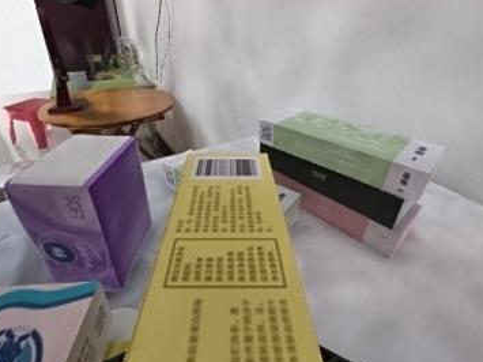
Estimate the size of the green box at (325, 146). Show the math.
True span ≈ 18.5 cm
Endpoints: (258, 128), (432, 175)
Span in the image = √((432 - 258)² + (175 - 128)²) = 180 px
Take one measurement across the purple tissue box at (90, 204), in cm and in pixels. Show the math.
True span ≈ 13.4 cm
Endpoints: (57, 145), (130, 272)
Span in the image = √((130 - 57)² + (272 - 145)²) = 146 px
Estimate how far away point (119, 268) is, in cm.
23.0
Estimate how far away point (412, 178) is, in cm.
23.1
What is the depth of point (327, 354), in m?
0.063
